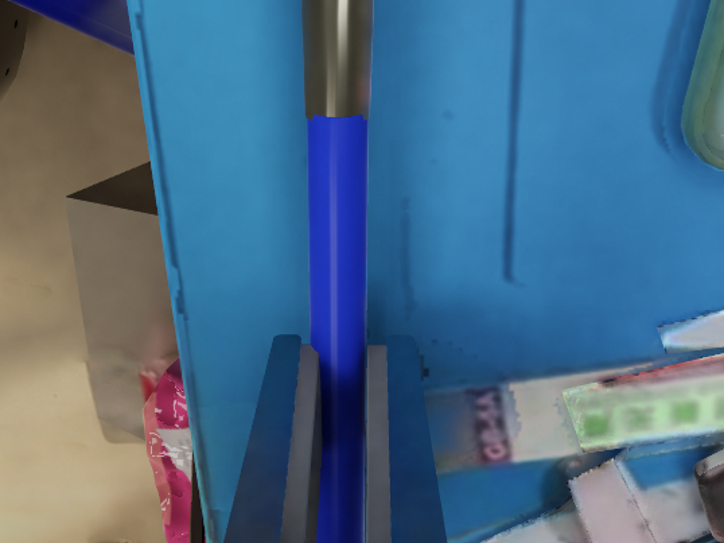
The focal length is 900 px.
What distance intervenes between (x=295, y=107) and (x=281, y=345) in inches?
1.58

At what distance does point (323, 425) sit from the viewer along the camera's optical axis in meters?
0.144

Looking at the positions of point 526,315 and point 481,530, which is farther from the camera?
point 481,530

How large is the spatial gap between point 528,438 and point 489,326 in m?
0.028

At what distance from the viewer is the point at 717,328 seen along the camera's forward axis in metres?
0.167

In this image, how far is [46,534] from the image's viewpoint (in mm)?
1160

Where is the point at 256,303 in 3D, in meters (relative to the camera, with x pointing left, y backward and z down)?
(0.020, -0.167, 0.006)

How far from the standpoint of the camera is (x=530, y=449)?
0.183m

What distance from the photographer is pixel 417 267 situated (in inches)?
6.44

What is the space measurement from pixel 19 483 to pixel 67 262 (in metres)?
0.326

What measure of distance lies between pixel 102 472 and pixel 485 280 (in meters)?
1.036

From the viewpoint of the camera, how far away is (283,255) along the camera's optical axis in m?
0.162

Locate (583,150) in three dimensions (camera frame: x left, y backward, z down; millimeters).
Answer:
(-38, -153, -21)

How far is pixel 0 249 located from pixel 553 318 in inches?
35.75

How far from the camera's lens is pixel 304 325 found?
16.9 centimetres

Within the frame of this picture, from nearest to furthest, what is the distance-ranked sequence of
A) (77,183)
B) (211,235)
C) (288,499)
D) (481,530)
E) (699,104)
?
(288,499) → (699,104) → (211,235) → (481,530) → (77,183)

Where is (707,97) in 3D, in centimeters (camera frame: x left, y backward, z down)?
(-5.4, -14.0, -2.7)

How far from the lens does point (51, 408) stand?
42.04 inches

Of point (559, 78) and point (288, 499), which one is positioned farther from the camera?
point (559, 78)

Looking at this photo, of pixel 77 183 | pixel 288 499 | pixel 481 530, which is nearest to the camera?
pixel 288 499

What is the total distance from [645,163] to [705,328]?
0.035 m

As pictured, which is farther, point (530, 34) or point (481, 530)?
point (481, 530)

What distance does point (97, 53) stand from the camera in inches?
34.30
